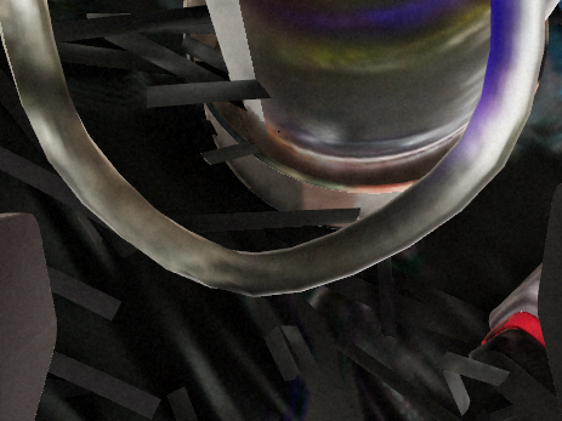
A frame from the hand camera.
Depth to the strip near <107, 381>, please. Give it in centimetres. Depth: 27.7 centimeters.
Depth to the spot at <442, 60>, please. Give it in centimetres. Depth: 21.2 centimeters.
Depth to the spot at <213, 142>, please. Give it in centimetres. Depth: 36.6 centimeters.
